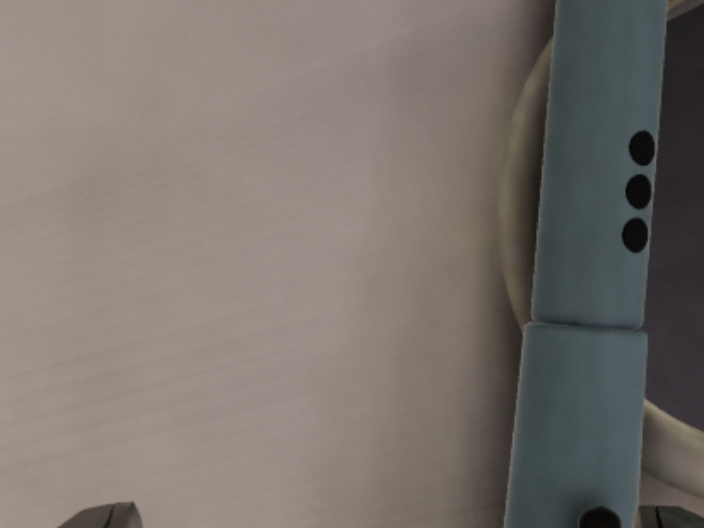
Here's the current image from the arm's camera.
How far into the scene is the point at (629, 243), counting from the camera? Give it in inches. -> 6.5 in, roughly.
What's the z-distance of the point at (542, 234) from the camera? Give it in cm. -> Its depth is about 17.0 cm.
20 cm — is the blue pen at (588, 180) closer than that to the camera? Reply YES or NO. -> YES
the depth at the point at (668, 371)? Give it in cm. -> That's 91.9 cm.
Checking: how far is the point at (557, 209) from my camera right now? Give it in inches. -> It's about 6.6 in away.
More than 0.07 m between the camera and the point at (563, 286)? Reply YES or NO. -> YES
